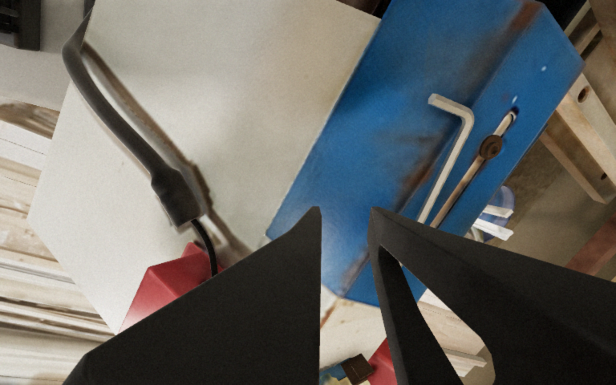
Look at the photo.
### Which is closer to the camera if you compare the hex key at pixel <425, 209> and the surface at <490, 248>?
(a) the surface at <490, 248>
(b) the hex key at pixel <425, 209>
a

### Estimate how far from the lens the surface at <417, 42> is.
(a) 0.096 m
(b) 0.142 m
b

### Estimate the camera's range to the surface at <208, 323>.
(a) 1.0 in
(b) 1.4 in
a

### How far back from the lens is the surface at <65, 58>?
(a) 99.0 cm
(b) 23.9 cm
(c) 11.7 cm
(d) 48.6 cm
b

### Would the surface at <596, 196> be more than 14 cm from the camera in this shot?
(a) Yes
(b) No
a

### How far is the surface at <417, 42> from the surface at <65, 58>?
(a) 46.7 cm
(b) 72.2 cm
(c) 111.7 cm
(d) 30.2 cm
d

